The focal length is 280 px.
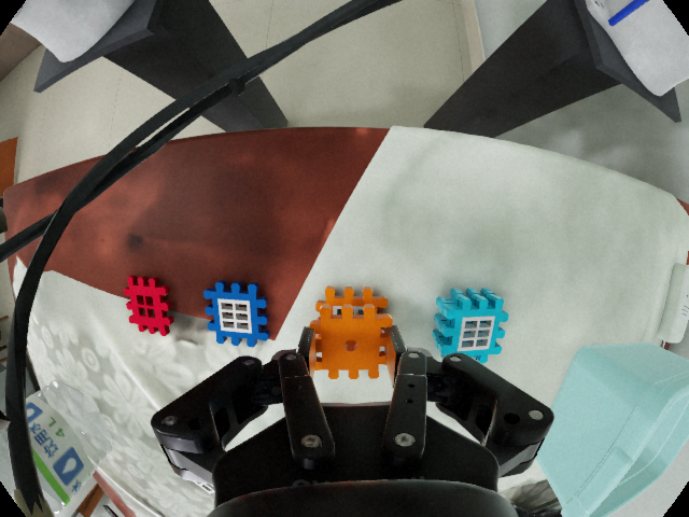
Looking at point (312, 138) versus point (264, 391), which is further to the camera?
point (312, 138)

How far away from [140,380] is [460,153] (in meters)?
0.340

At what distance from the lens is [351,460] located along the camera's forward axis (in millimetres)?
65

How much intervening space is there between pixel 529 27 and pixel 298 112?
0.833 metres

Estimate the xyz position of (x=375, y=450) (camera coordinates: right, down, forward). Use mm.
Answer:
(9, 55, 68)

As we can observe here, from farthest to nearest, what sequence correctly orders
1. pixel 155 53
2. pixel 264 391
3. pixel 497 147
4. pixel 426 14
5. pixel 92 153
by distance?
pixel 92 153 > pixel 426 14 > pixel 155 53 > pixel 497 147 > pixel 264 391

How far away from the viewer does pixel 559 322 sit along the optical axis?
0.197m

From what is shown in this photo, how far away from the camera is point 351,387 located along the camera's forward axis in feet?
0.668

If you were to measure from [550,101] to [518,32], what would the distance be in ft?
0.442

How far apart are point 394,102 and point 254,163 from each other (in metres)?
0.948

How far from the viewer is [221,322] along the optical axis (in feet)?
0.617

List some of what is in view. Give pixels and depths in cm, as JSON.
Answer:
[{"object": "red block", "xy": [160, 321], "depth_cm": 19.0}, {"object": "blue block", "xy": [219, 311], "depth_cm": 18.7}, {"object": "teal block", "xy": [484, 349], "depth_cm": 17.1}, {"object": "orange block", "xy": [348, 355], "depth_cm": 16.2}]

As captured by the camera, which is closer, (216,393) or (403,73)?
(216,393)

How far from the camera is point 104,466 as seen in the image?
0.242 metres

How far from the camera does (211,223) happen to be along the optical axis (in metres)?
0.184

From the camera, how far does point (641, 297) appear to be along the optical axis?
19.4 centimetres

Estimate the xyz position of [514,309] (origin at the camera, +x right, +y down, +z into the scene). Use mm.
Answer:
(134, 41, 194)

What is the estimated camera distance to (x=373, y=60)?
904 mm
